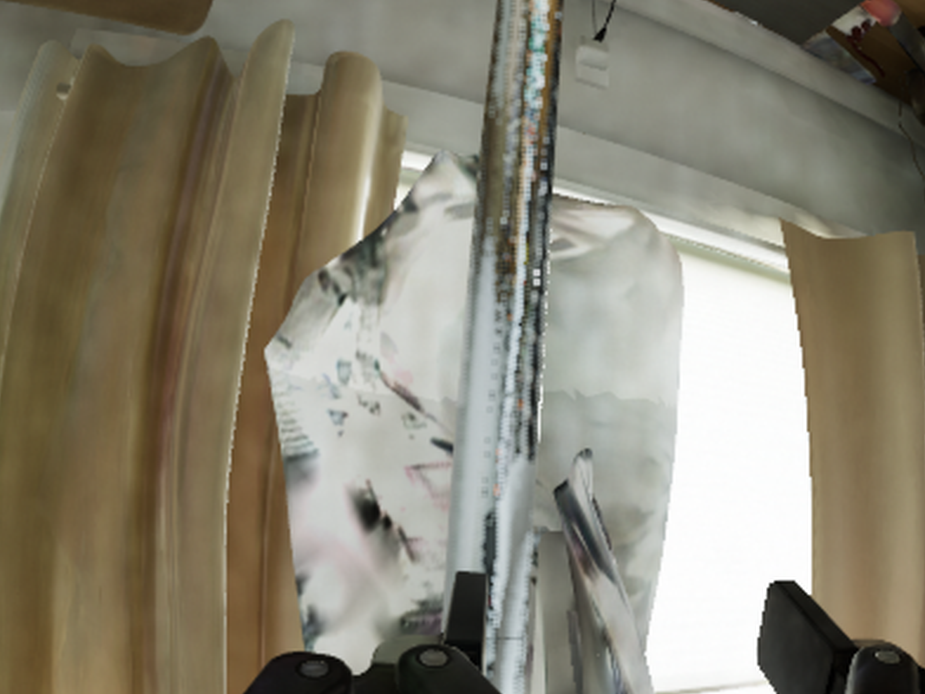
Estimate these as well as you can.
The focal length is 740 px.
Measured from the fingertips, the clothes rack at (503, 185) is 13.0 cm away.
The sideways correction needed to align the end effector with pixel (352, 414) is 8.2 cm to the left.
Between pixel (515, 593) and pixel (369, 404), the closer to the fingers is pixel (515, 593).
